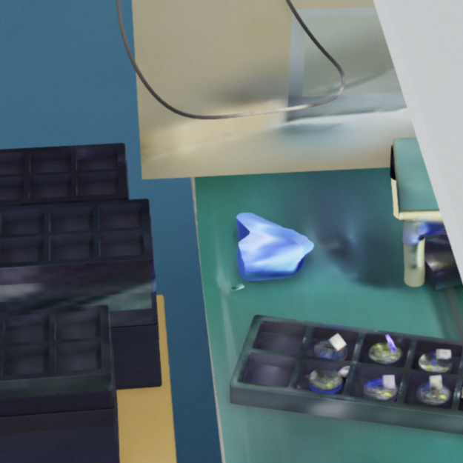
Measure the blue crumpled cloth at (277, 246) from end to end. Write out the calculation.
Actual size ~ 10.3 cm
Endpoints: (237, 246), (313, 246)
Size in the image = 313 - 237 = 76 px
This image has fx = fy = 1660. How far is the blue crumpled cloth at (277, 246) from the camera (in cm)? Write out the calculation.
Depth = focal length * actual size / size in the image = 1660 * 10.3 / 76 = 225.0 cm
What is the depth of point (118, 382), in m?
2.319
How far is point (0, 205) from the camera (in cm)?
228.5
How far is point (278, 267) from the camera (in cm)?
220.0
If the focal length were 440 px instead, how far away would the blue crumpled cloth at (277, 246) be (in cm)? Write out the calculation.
Depth = focal length * actual size / size in the image = 440 * 10.3 / 76 = 59.6 cm
